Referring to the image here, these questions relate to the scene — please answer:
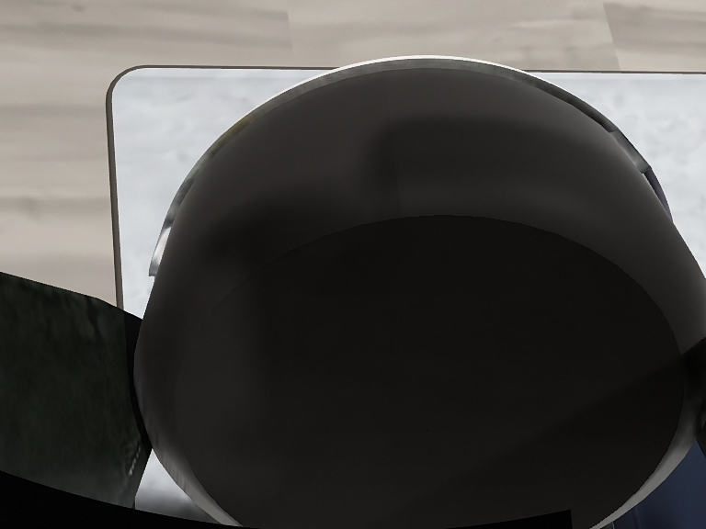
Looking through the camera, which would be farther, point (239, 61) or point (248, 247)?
point (239, 61)

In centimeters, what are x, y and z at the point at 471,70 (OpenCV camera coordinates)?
(1.7, -2.7, 10.3)

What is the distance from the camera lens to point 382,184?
8.2 centimetres

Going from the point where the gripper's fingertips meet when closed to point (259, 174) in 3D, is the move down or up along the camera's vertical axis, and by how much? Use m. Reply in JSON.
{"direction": "up", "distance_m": 0.019}

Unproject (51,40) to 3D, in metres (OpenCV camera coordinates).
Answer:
(-0.220, -0.163, 0.537)

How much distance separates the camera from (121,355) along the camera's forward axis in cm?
9.6

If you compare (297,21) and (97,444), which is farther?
(297,21)

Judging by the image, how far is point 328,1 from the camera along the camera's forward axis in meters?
0.607

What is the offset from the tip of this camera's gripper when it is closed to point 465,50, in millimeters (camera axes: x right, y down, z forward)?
(86, -190, 515)

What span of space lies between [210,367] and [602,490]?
0.199 feet

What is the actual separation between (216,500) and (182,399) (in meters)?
0.021

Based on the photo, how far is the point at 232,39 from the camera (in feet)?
1.884

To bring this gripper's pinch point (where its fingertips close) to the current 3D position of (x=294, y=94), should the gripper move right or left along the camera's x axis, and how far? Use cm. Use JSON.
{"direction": "left", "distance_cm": 1.8}

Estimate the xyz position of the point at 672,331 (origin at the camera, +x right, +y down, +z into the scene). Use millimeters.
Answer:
(40, 8, 92)

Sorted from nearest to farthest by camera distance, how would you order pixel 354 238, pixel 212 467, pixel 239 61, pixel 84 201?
1. pixel 354 238
2. pixel 212 467
3. pixel 84 201
4. pixel 239 61

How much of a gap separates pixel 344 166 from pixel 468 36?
0.589 meters

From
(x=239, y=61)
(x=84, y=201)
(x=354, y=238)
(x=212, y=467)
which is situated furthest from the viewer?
(x=239, y=61)

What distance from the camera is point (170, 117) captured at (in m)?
0.224

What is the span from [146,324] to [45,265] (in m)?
0.432

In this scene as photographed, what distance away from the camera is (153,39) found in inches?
21.94

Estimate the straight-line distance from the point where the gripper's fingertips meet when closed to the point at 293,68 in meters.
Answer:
0.149

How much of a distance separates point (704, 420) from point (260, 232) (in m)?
0.070

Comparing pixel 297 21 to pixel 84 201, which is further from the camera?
pixel 297 21

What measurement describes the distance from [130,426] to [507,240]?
5.6 centimetres

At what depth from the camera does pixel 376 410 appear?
9.9 cm

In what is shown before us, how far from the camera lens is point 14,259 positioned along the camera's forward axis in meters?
0.485

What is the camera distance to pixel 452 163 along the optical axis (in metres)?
0.082
